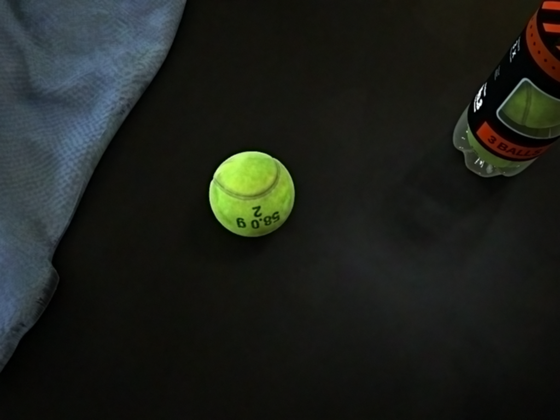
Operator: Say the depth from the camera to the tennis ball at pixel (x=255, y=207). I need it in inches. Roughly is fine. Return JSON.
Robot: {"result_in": 17}
